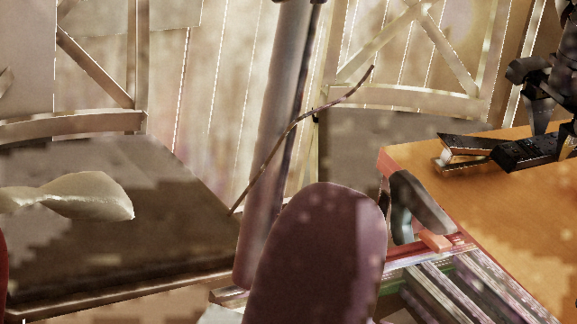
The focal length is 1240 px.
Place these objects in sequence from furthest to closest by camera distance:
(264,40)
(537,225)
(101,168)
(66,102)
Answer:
(264,40) > (66,102) > (101,168) > (537,225)

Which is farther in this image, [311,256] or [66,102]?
[66,102]

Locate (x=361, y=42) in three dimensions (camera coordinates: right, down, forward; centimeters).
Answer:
(15.9, -25.9, 267.9)

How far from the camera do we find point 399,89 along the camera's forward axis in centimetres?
245.8

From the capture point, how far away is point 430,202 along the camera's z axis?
1.441m

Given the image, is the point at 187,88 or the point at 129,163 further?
the point at 187,88

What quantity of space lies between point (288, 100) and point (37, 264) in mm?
797

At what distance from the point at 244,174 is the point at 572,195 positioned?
104.9 centimetres

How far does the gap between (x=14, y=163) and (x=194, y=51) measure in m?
0.514

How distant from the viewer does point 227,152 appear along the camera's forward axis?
8.718ft

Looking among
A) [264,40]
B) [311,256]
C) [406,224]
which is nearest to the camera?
[311,256]

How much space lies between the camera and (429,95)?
8.102 feet

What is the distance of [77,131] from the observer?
7.226ft

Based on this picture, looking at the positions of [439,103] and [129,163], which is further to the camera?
[439,103]

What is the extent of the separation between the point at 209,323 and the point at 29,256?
719 millimetres

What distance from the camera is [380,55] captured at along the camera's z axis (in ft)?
8.946

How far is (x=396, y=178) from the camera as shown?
4.842 ft

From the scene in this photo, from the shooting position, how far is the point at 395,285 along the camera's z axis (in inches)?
55.38

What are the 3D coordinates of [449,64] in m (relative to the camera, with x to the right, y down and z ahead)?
(0.321, -0.195, 2.465)

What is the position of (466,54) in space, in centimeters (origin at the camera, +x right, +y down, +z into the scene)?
(41.2, -24.9, 286.0)

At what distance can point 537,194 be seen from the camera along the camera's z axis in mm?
1786

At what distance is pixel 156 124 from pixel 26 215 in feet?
1.956

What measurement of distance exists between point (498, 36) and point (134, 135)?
0.742 metres
